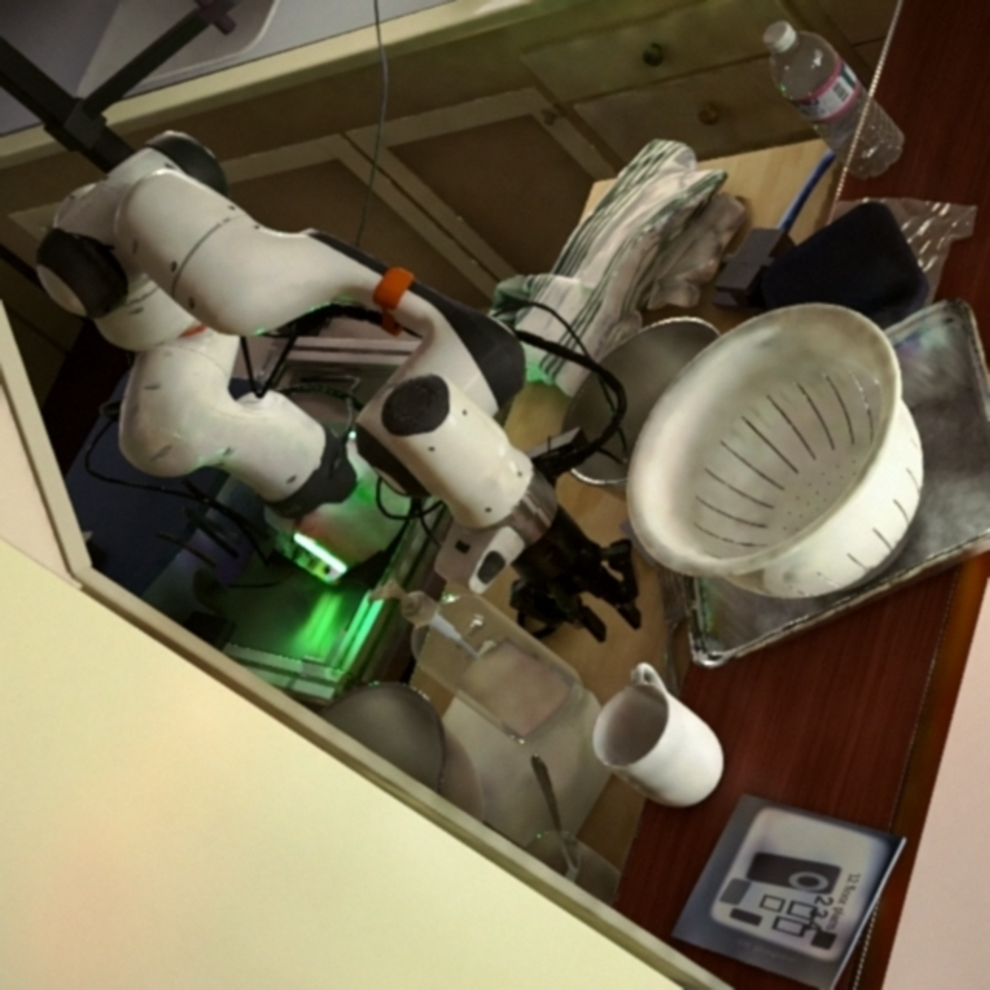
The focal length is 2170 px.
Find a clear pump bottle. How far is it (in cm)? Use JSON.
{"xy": [491, 673], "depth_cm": 220.1}
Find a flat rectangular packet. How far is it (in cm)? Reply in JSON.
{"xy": [760, 870], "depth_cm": 180.2}
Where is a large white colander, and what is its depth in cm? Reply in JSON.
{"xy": [850, 546], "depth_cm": 179.0}
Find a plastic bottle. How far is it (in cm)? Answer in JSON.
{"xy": [811, 65], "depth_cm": 206.4}
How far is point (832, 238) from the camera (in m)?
2.128
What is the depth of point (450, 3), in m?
3.243
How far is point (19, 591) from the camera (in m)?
1.225
